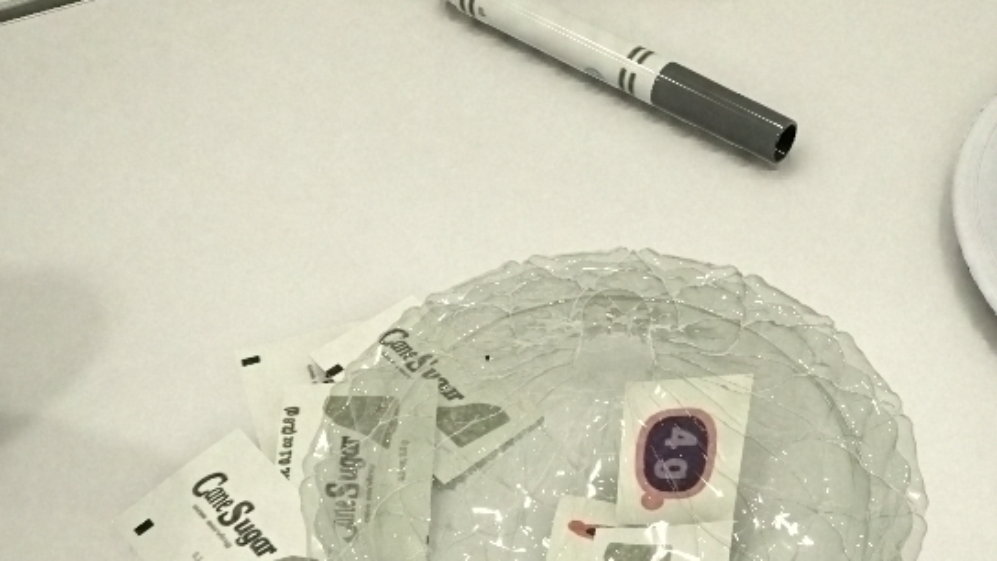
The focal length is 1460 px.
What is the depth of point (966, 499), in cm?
37.2
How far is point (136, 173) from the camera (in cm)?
44.3
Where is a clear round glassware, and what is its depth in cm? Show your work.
Pixel: (462, 495)
Edges: (306, 533), (921, 476)
Size in the image = √((921 − 306)² + (533 − 476)²) = 618 px
Real size ≈ 12.5 cm
Depth = focal length × real size / size in the image = 1460 × 12.5 / 618 = 29.5 cm
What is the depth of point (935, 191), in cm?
44.5
